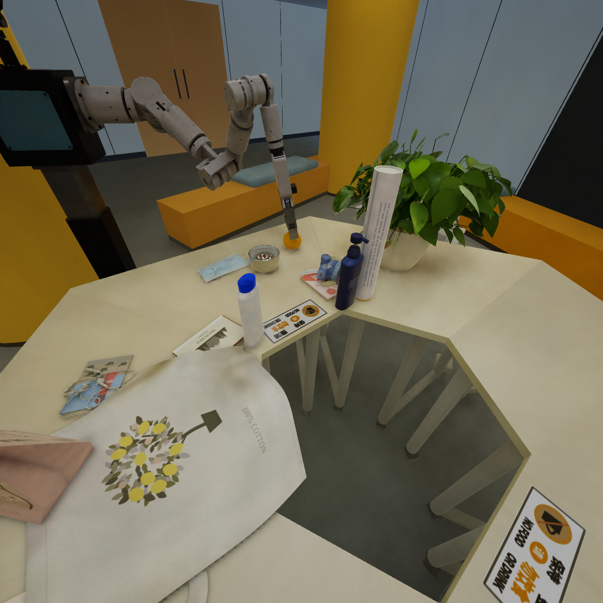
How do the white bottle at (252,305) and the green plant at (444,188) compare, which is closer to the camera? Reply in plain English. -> Closer: the white bottle
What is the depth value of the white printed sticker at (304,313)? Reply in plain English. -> About 819 millimeters from the camera.
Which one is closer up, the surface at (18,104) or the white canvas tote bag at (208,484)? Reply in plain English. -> The white canvas tote bag at (208,484) sits closer.
